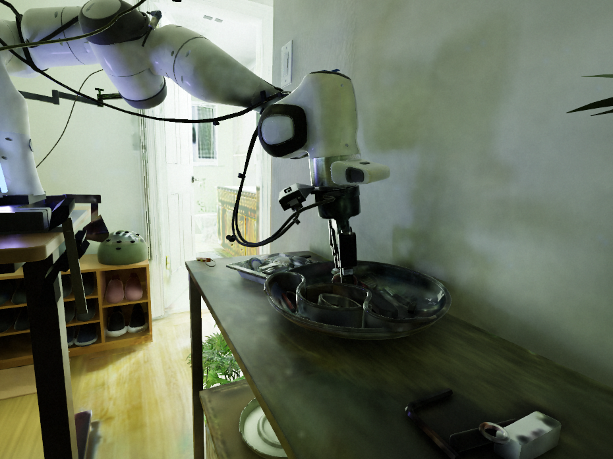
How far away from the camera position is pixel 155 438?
1.198 metres

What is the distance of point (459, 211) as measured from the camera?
51.7 centimetres

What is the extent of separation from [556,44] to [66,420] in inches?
50.02

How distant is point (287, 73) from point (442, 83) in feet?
2.031

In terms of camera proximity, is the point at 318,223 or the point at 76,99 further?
the point at 76,99

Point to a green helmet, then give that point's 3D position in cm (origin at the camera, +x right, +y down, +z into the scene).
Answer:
[115, 251], at (-101.8, 11.6, 173.5)

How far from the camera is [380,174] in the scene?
1.649 feet

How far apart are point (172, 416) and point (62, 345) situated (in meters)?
0.656

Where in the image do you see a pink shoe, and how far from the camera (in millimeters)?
(136, 294), 1810 millimeters

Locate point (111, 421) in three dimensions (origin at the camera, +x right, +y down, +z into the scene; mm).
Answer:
(-766, 751, 1273)

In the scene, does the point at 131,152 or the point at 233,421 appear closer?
the point at 233,421

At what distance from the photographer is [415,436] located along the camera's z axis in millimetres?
281

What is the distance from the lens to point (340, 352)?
0.410 metres

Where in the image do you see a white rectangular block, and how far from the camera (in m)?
[538,432], 0.263 m

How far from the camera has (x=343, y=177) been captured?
20.25 inches

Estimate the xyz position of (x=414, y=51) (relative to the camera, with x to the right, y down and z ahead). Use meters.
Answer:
(0.188, -0.310, 0.582)

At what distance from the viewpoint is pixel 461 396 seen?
1.104 feet

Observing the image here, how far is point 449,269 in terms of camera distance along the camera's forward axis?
0.538 meters

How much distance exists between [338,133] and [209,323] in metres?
1.922

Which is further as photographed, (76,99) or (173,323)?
(173,323)
